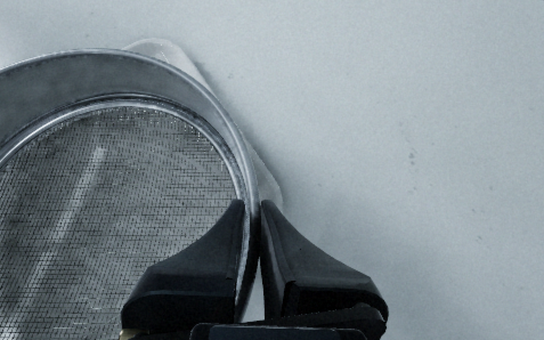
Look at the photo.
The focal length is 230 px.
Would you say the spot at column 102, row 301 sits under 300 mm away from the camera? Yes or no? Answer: yes
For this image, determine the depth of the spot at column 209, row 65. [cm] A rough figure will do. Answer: 20 cm
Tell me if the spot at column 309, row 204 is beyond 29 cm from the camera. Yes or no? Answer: no
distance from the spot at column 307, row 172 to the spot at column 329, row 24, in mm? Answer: 148 mm
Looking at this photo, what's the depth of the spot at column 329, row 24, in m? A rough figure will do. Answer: 0.23 m
